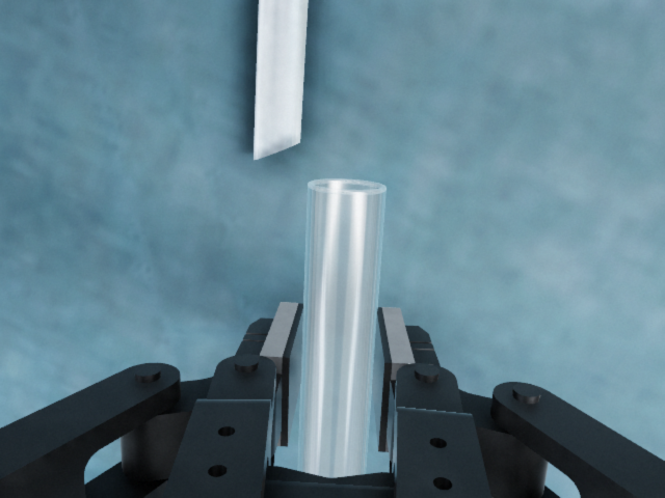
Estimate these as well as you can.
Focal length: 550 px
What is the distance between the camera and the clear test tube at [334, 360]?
Roughly 14.2 centimetres
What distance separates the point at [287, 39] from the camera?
Roughly 14.3 centimetres
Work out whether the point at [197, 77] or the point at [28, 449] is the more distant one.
The point at [197, 77]
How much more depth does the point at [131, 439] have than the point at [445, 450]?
Roughly 2.5 centimetres
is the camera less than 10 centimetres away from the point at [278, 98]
No
